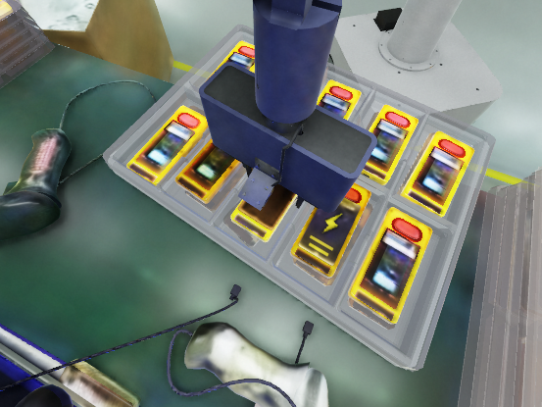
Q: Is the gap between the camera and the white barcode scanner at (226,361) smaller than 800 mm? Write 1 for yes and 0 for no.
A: 1
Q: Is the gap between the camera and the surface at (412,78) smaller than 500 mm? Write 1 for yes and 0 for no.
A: 0
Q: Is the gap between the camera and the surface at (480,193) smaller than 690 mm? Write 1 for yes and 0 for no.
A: 1
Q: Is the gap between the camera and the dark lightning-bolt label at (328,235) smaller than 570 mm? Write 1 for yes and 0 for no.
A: 1
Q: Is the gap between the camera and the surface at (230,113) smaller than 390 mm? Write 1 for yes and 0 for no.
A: 1
